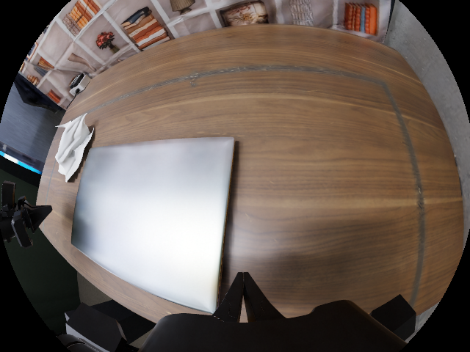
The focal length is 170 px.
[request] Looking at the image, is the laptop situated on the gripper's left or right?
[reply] Left
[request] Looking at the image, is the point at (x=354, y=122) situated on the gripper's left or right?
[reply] Right
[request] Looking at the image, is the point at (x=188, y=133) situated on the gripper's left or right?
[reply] Left
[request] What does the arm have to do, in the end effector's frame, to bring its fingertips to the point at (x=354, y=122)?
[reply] Right: 18.7 cm, up: 14.8 cm and forward: 12.4 cm
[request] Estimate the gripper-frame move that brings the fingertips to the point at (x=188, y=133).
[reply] Left: 8.2 cm, up: 12.0 cm and forward: 16.4 cm
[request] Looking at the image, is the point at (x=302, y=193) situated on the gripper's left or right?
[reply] Right
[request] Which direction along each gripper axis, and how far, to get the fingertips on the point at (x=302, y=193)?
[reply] Right: 7.9 cm, up: 4.3 cm and forward: 8.7 cm
